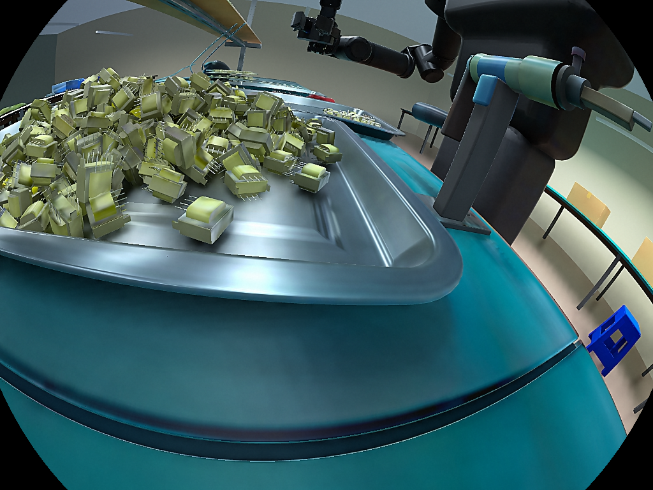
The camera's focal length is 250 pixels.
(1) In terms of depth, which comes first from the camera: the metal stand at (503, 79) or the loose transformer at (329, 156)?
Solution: the metal stand
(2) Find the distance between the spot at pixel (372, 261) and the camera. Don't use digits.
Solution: ten centimetres
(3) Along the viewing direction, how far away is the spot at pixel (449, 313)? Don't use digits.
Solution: nine centimetres
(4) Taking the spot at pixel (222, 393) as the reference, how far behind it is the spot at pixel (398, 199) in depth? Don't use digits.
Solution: seven centimetres
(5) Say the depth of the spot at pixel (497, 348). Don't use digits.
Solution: eight centimetres
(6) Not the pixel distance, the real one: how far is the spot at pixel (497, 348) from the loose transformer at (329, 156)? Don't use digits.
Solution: sixteen centimetres
